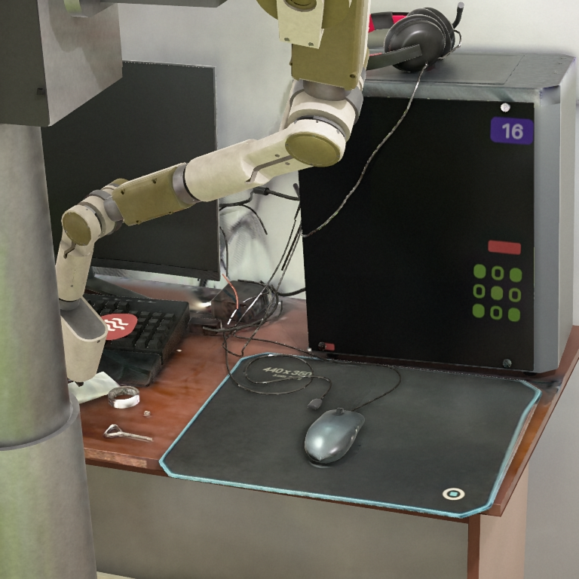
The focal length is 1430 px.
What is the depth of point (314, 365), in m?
2.098
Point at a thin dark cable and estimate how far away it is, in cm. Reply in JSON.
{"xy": [315, 403], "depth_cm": 197.6}
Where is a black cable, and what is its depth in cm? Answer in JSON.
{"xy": [264, 191], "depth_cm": 217.7}
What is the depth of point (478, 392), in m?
1.994
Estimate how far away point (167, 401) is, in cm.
202.7
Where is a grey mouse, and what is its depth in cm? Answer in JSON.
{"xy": [319, 446], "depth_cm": 184.6}
